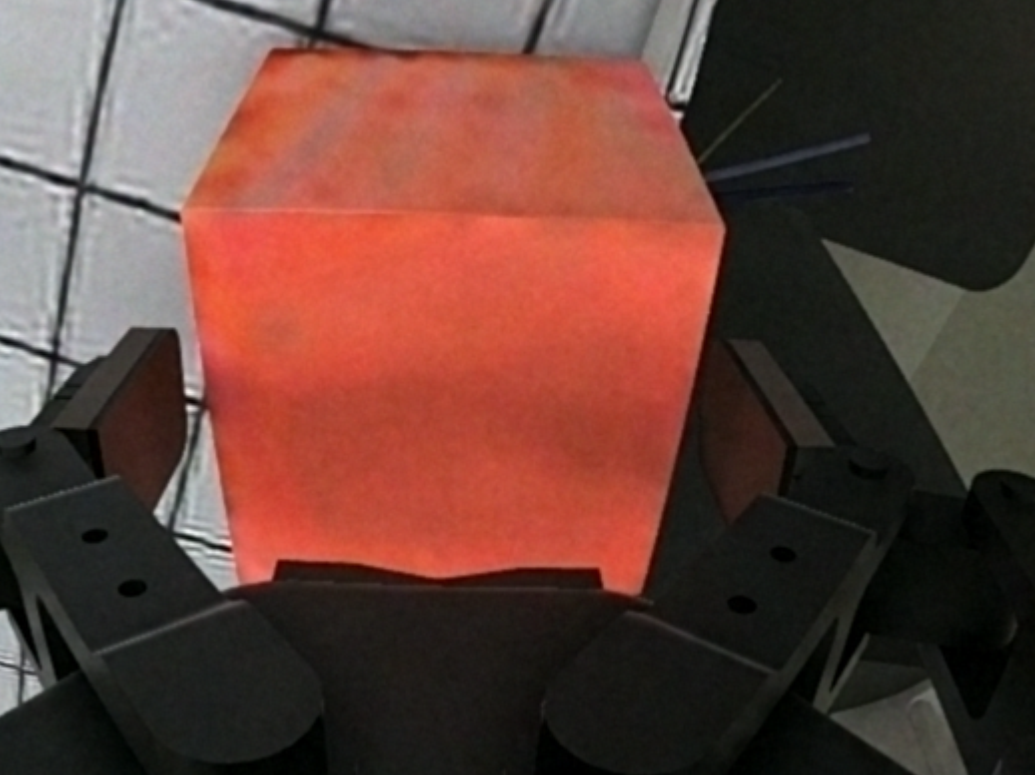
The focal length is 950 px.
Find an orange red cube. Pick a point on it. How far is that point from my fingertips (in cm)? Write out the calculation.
Where the fingertips would meet: pixel (444, 376), depth ≈ 15.3 cm
Orange red cube: pixel (478, 206), depth ≈ 11.7 cm
Ahead = object depth - fingertip depth = 11.7 - 15.3 = -3.6 cm
Right of the fingertips ≈ 0.3 cm
Down from the fingertips ≈ -2.2 cm
Distance = √(ahead² + right² + down²) = √((-3.6)² + 0.3² + (-2.2)²) = 4.2 cm
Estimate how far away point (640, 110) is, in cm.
14.8
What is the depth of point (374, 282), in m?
0.121
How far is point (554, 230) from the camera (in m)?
0.116
